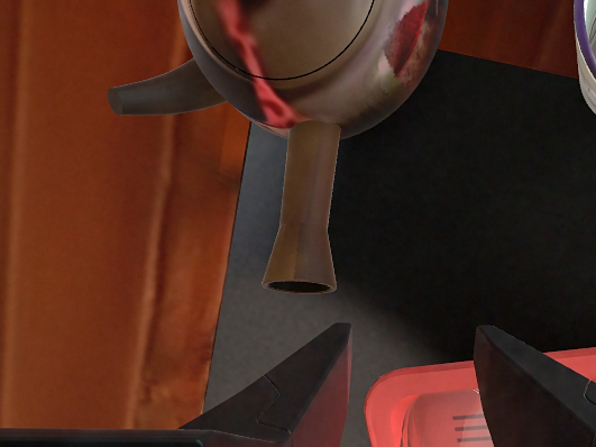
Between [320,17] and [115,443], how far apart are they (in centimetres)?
16.3

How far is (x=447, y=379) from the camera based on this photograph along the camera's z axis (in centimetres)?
17.2

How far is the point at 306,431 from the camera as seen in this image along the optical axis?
0.064 metres

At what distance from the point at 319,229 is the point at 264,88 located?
62mm

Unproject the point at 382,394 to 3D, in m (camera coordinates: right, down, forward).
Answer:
(0.039, 0.077, 0.185)

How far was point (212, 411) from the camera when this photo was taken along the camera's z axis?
0.210 feet

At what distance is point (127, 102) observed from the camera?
21.0cm

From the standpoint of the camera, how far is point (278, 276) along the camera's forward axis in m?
0.163

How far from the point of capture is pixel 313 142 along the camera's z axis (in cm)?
18.7

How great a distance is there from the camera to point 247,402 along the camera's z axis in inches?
2.60

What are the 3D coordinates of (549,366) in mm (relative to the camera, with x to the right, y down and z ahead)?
(47, 27, 71)

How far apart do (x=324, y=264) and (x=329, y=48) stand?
0.265 ft

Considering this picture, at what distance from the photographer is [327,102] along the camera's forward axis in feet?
0.607
